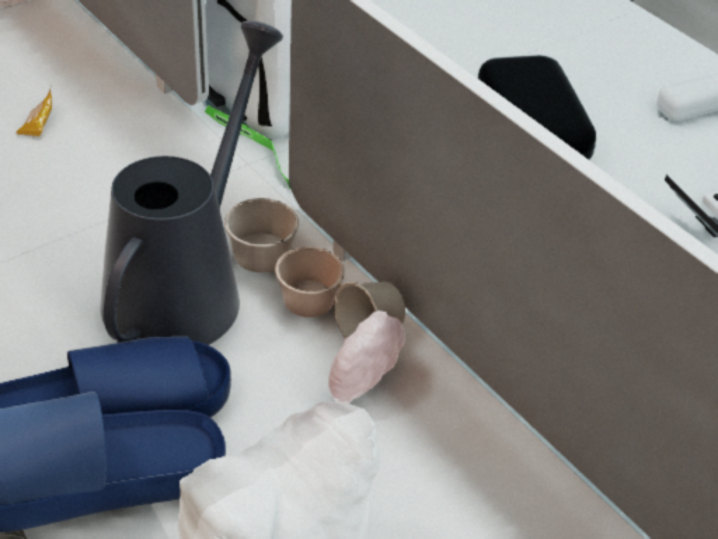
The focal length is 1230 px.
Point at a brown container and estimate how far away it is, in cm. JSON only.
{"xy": [271, 229], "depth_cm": 144.6}
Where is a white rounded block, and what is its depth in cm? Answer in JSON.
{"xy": [675, 107], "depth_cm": 165.4}
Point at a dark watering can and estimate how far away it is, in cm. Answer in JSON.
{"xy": [140, 291], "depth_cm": 125.7}
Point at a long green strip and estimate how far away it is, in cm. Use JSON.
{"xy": [268, 145], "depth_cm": 157.5}
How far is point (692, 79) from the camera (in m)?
1.757
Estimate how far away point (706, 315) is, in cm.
96.6
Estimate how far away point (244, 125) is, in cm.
158.8
